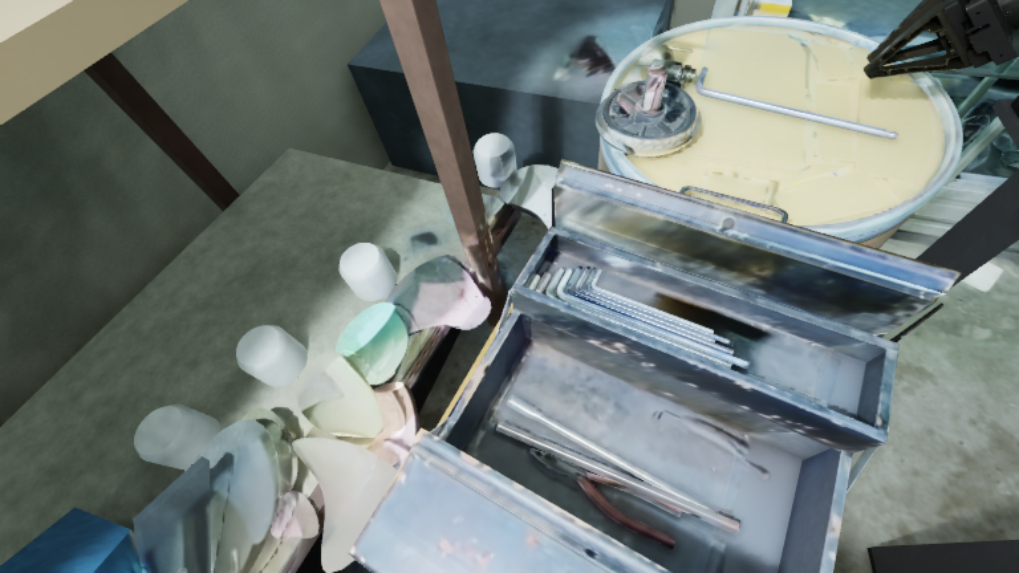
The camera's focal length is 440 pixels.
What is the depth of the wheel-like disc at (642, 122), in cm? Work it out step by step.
Real size ≈ 11.7 cm
Edges: (610, 144), (687, 93)
Size in the image = √((687 - 610)² + (144 - 93)²) = 92 px
Depth = focal length × real size / size in the image = 440 × 11.7 / 92 = 56.0 cm
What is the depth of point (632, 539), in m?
0.482
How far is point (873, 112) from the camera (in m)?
0.536
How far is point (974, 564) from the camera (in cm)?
57.6
